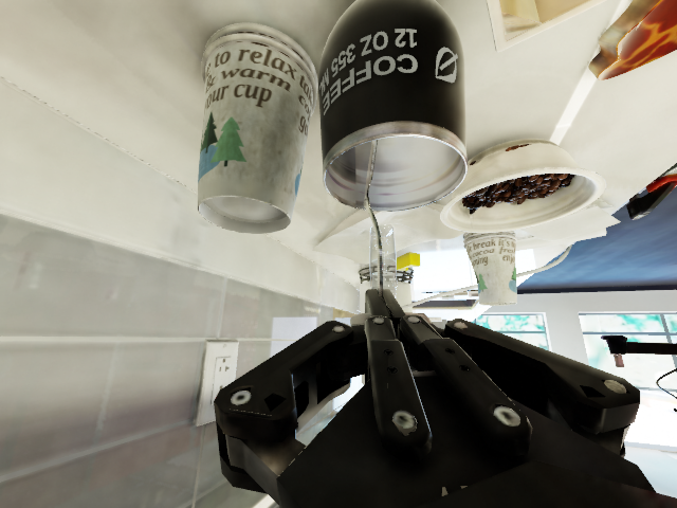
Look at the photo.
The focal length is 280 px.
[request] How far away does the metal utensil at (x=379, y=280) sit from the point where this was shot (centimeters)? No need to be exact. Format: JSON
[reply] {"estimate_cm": 16}
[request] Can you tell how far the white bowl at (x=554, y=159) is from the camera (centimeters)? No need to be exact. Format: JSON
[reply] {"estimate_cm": 26}
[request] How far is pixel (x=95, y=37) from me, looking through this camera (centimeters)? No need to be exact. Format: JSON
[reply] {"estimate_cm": 20}
